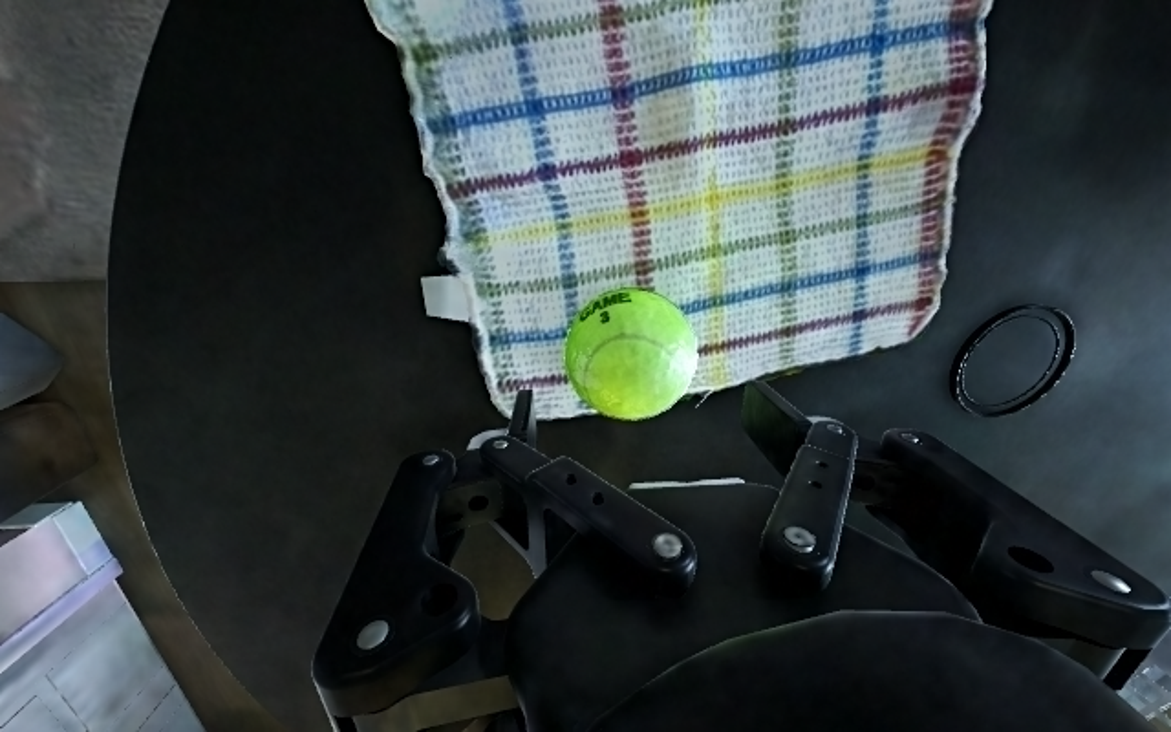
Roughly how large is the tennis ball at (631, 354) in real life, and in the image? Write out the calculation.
True size ≈ 6.4 cm
Edge pixels: (563, 354), (697, 354)
Size in the image = 697 - 563 = 134 px
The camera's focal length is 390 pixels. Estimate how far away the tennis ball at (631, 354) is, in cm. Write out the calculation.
Distance from the camera = focal length × true size / size in the image = 390 × 6.4 / 134 = 18.6 cm
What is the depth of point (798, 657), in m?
0.037
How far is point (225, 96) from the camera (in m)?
0.185
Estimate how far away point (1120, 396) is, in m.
0.287
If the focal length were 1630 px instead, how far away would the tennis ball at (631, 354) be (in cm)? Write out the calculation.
Distance from the camera = focal length × true size / size in the image = 1630 × 6.4 / 134 = 77.9 cm
